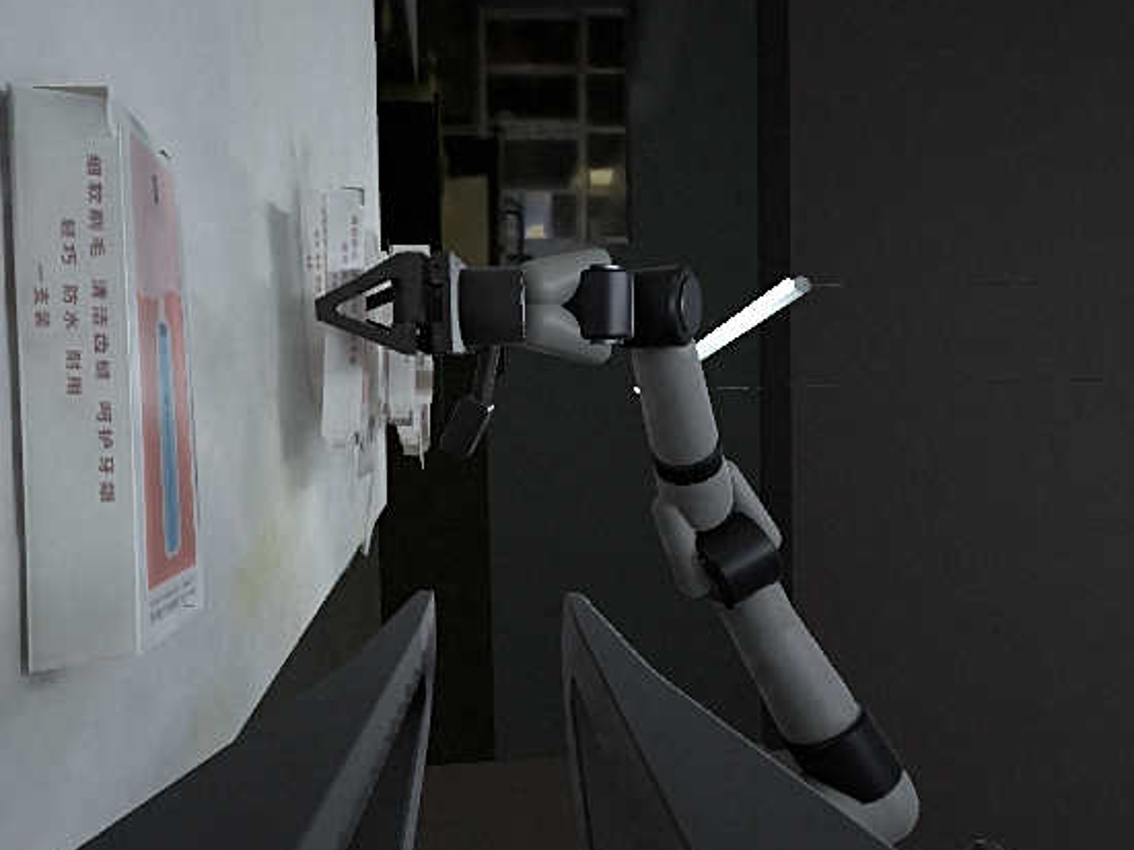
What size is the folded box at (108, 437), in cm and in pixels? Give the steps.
Physical size ≈ 17.3 cm
Opposite edges: (94, 86), (117, 658)
Apparent size = √((117 - 94)² + (658 - 86)²) = 572 px
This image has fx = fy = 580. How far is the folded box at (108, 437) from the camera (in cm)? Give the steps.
Distance from the camera = focal length · physical size / apparent size = 580 · 17.3 / 572 = 17.5 cm
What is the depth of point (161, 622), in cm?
19.5
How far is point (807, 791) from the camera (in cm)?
5.2
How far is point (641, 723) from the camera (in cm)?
6.3
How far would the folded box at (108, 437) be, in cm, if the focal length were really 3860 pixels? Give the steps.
Distance from the camera = focal length · physical size / apparent size = 3860 · 17.3 / 572 = 116.7 cm
